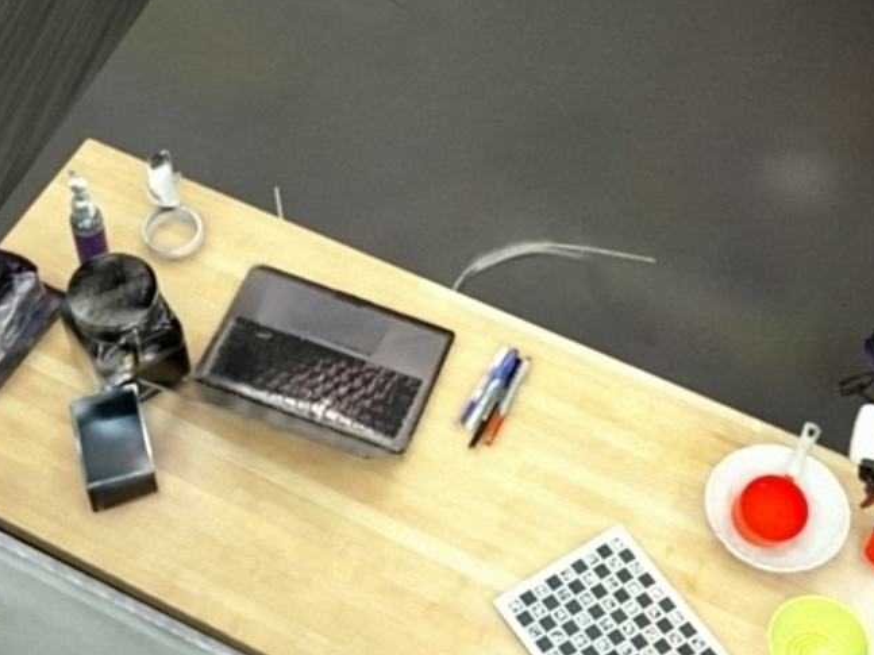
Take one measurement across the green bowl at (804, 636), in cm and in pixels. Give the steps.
Actual span ≈ 11.5 cm
Opposite edges: (770, 645), (869, 645)
Span in pixels = 869 - 770 = 99 px
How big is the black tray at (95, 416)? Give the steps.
Actual span ≈ 15.3 cm
Opposite edges: (100, 391), (125, 504)
Span in pixels = sqrt((125 - 100)^2 + (504 - 391)^2) = 116 px
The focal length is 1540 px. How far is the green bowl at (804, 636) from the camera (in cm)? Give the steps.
Distance from the camera = focal length * actual span / span in pixels = 1540 * 11.5 / 99 = 178.9 cm
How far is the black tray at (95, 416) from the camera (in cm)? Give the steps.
Distance from the camera = focal length * actual span / span in pixels = 1540 * 15.3 / 116 = 203.1 cm
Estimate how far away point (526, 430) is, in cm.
206.4
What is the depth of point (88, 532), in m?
1.993
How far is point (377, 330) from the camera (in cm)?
214.8
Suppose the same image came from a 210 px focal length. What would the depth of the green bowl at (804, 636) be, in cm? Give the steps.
Distance from the camera = focal length * actual span / span in pixels = 210 * 11.5 / 99 = 24.4 cm
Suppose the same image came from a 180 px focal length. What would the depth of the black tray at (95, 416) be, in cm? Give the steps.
Distance from the camera = focal length * actual span / span in pixels = 180 * 15.3 / 116 = 23.7 cm
